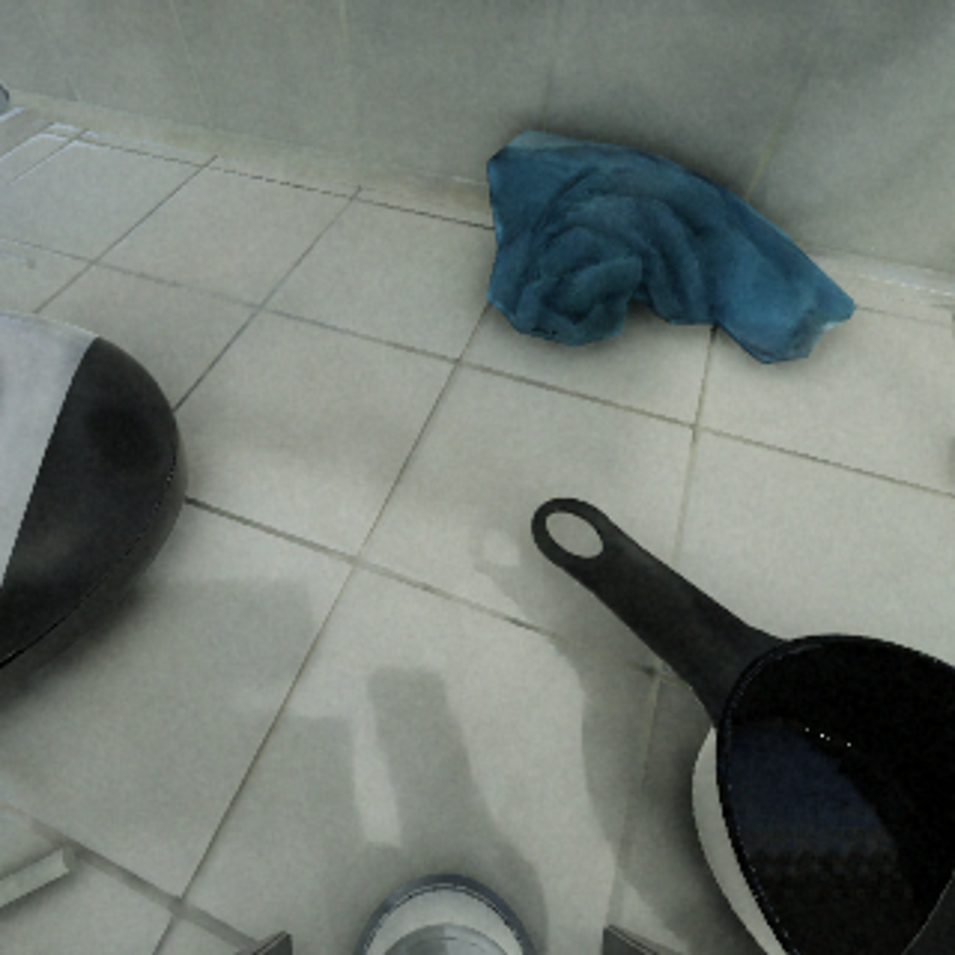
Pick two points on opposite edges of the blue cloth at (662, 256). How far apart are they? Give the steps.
Physical size ≈ 17.0 cm
Edge pixels: (495, 228), (841, 287)
Size in pixels = sqrt((841 - 495)^2 + (287 - 228)^2) = 351 px
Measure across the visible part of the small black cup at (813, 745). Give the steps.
Physical size ≈ 7.7 cm
Edge pixels: (738, 915), (862, 636)
Size in pixels = sqrt((862 - 738)^2 + (915 - 636)^2) = 305 px
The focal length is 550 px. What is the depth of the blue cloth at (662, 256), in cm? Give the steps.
Distance from the camera = focal length * physical size / size in pixels = 550 * 17.0 / 351 = 26.6 cm
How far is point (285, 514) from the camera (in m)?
0.22
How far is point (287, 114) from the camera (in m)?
0.35
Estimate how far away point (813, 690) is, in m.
0.16
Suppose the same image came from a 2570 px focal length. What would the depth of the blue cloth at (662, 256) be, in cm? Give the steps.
Distance from the camera = focal length * physical size / size in pixels = 2570 * 17.0 / 351 = 124.5 cm
